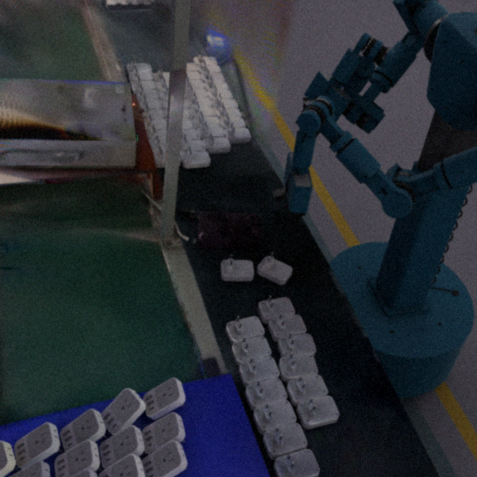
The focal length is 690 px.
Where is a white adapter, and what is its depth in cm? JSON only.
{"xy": [242, 267], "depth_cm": 181.6}
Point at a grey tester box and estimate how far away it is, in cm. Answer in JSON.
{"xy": [85, 111], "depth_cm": 190.2}
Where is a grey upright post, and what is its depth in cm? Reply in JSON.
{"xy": [167, 220], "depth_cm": 183.5}
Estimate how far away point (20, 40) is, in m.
2.569
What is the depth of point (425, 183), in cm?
171.7
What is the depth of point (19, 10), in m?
2.743
